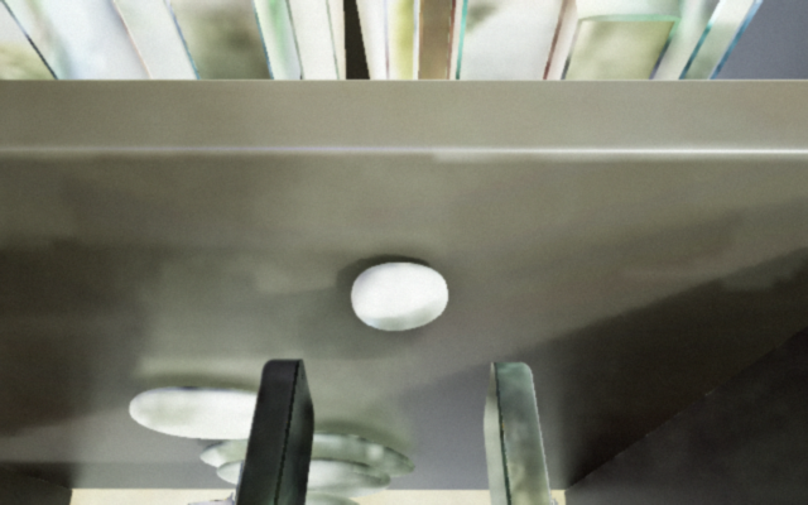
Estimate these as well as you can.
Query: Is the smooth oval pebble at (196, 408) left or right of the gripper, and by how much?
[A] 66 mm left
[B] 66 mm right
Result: A
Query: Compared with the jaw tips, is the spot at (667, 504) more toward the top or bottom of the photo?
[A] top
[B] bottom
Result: B
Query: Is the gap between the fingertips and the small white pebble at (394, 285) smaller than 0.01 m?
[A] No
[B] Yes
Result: A
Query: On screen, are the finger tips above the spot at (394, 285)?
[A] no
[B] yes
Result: A
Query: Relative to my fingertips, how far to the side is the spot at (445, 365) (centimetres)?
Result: 1.4 cm right
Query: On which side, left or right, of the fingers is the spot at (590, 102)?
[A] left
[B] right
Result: B
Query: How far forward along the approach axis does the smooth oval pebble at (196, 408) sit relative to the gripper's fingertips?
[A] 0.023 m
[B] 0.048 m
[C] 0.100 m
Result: B
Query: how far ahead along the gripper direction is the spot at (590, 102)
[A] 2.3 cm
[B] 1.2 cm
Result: A
